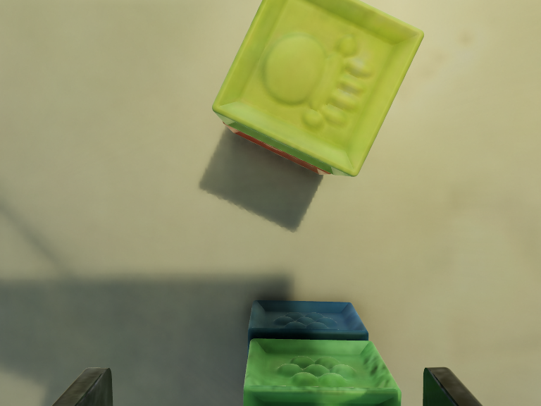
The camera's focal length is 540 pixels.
The vector from the yellow-green building block located at (338, 108) to the spot at pixel (203, 127) has a length of 121 millimeters.
Measured from the camera, the farther of the yellow-green building block located at (338, 108) and the spot at pixel (29, 72) is the spot at pixel (29, 72).
The spot at pixel (339, 188) sits 290 millimeters from the camera.
